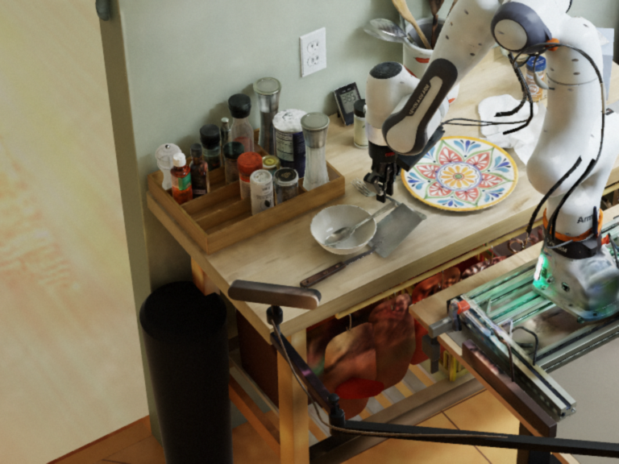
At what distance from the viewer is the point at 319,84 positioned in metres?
3.99

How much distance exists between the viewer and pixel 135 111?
3.72 meters

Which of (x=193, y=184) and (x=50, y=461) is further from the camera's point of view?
(x=50, y=461)

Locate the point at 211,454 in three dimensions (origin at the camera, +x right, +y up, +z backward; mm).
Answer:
(-246, -559, -4248)

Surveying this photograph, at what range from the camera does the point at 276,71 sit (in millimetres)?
3891

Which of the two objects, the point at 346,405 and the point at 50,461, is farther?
the point at 50,461

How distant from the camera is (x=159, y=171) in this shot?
384.3cm

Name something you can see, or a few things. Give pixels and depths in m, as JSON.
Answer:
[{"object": "hanging oven mitt", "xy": [345, 354], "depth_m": 3.756}, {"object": "spatula", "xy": [398, 222], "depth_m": 3.712}]

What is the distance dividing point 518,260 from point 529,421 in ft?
1.60

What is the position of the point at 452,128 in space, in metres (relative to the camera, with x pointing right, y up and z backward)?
(0.339, 0.246, -4.019)

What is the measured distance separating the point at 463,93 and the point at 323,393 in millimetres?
1233

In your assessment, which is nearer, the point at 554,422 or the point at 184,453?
the point at 554,422

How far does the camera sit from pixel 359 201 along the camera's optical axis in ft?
12.55

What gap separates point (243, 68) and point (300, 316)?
0.62 metres

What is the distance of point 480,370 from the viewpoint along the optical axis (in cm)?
349.1

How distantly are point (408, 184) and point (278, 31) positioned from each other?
0.45 metres

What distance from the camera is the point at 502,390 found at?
3442mm

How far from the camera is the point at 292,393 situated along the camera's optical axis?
3.77m
